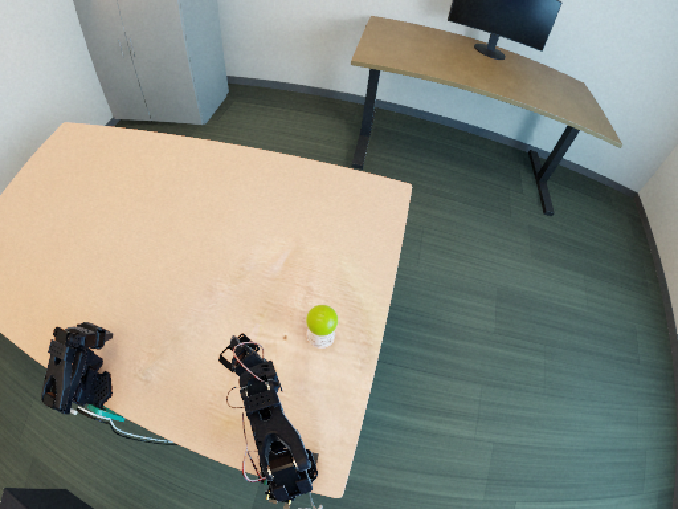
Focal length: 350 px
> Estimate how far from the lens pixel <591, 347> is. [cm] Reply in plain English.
In camera coordinates, pixel <591, 347> has a depth of 151cm.
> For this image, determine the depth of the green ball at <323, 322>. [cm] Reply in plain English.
The z-distance from the camera to the green ball at <323, 322> is 63cm.
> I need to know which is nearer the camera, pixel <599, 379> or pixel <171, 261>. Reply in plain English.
Measured from the camera, the closer of pixel <599, 379> and pixel <171, 261> is pixel <171, 261>.
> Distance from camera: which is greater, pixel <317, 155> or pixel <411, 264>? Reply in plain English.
Between pixel <317, 155> and pixel <411, 264>, the more distant from the lens is pixel <317, 155>.
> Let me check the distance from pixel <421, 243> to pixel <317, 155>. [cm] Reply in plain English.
As the crow flies, pixel <421, 243> to pixel <317, 155> is 85cm.
